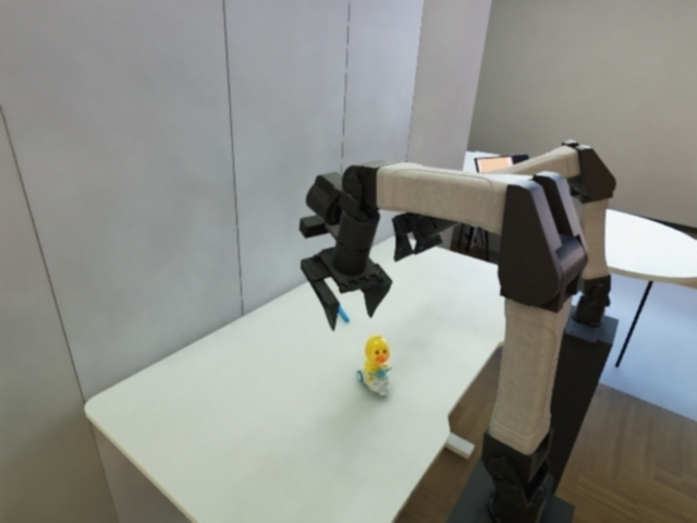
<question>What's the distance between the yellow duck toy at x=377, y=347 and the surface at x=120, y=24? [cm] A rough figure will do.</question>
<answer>Approximately 72 cm</answer>
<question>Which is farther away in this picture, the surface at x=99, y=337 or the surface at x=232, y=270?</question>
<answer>The surface at x=232, y=270</answer>
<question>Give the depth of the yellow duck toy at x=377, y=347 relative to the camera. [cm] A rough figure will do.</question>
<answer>Approximately 85 cm</answer>
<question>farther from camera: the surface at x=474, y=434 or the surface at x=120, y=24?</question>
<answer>The surface at x=474, y=434</answer>
